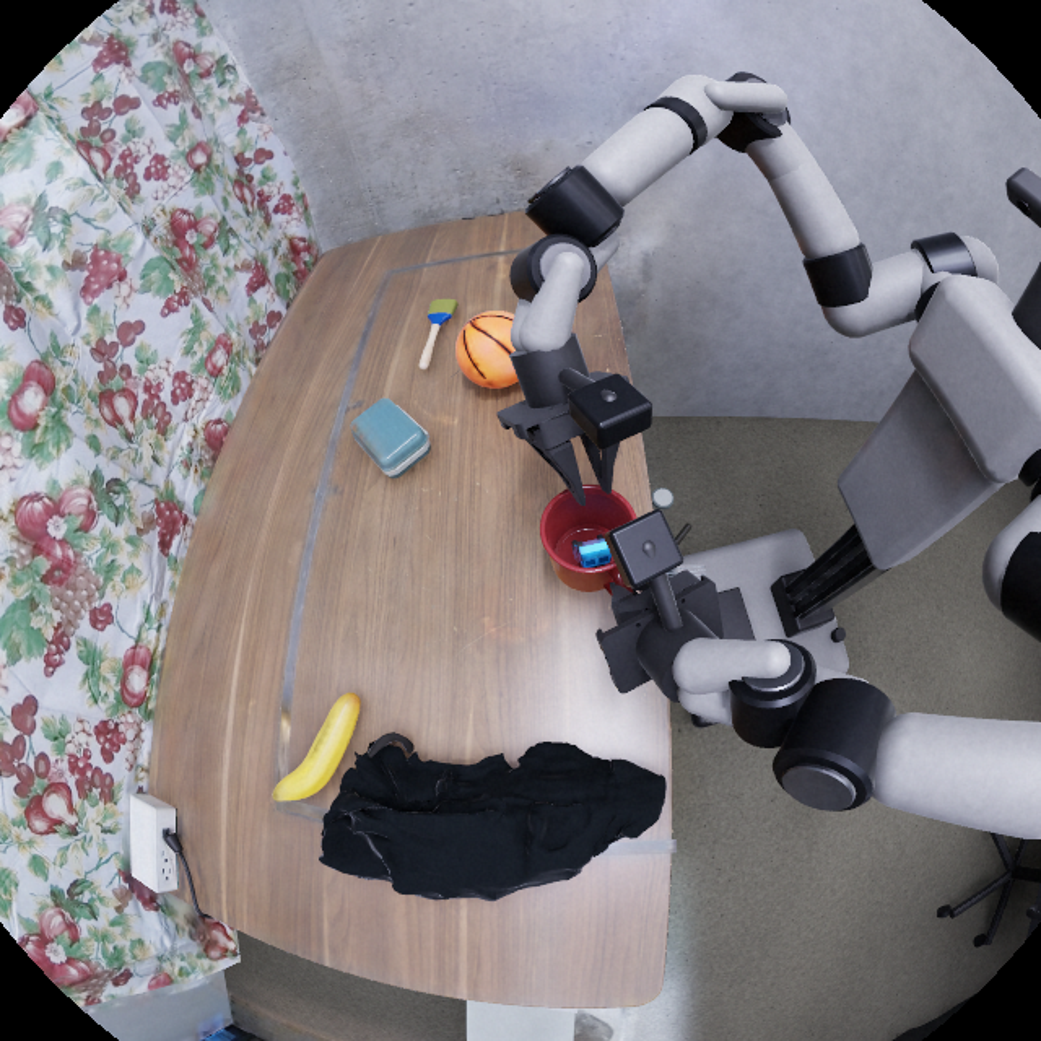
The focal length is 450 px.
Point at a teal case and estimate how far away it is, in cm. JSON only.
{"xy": [383, 433], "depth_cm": 60.0}
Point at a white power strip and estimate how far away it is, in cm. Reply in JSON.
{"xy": [150, 844], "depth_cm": 36.3}
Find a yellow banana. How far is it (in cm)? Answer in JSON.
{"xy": [324, 744], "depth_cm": 43.4}
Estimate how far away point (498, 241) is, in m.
0.90
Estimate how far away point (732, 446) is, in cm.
157.3
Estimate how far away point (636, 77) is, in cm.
61.8
